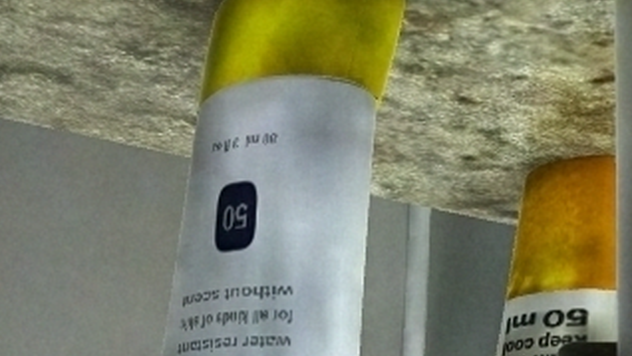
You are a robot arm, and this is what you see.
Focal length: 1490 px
- depth of pixel (505, 327): 14.5 in
- pixel (631, 60) distance from lens: 5.8 in
- pixel (450, 82) camera range: 13.4 in
- front-most of pixel (569, 140), pixel (356, 215): Pixel (356, 215)
- pixel (589, 162) range from camera: 14.4 in
